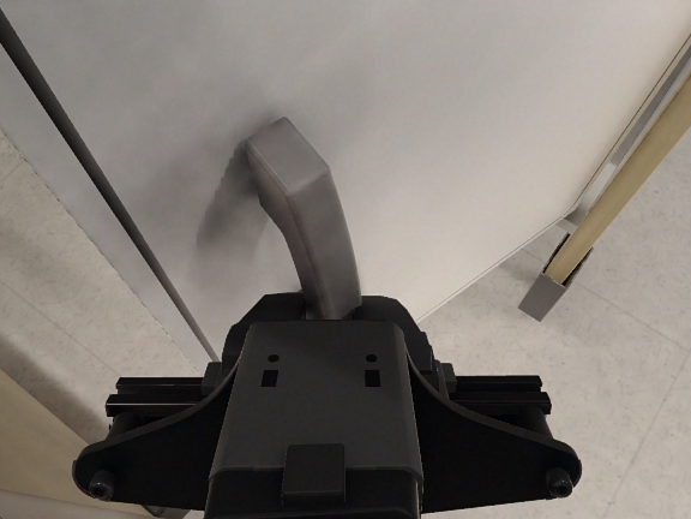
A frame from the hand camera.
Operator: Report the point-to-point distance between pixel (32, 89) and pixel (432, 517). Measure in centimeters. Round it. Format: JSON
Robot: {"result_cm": 48}
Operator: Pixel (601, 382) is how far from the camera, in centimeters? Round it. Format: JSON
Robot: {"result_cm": 55}
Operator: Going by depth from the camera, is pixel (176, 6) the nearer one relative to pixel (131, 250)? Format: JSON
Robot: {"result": true}
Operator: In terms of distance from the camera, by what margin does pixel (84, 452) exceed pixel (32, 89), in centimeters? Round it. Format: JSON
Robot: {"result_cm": 4}
